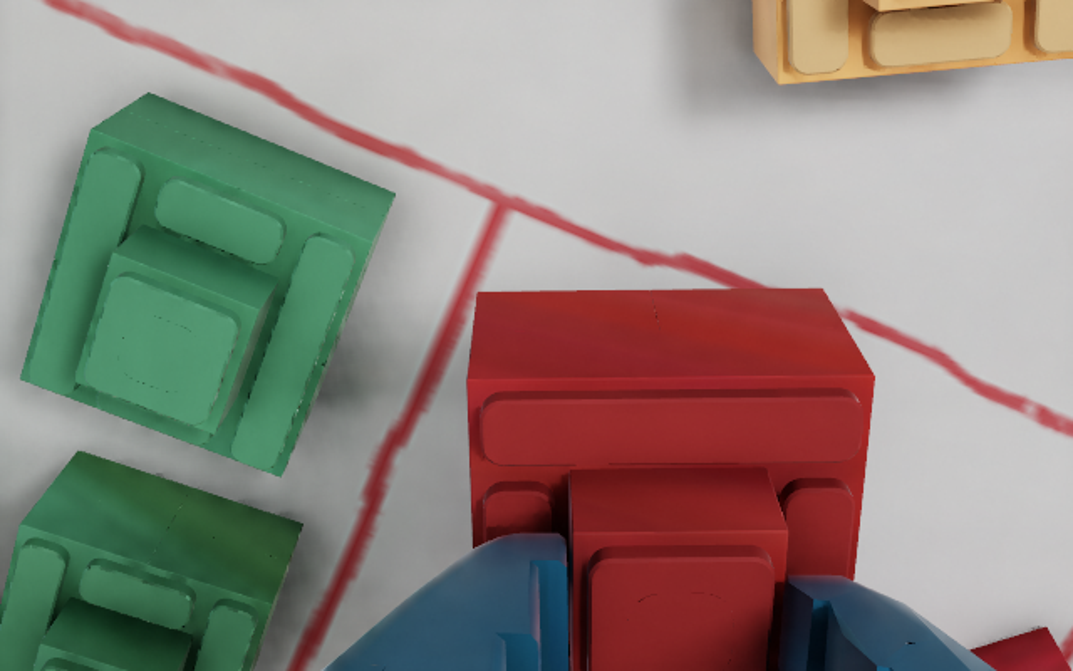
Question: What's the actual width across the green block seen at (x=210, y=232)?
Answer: 3.2 cm.

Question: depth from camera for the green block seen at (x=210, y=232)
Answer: 13.4 cm.

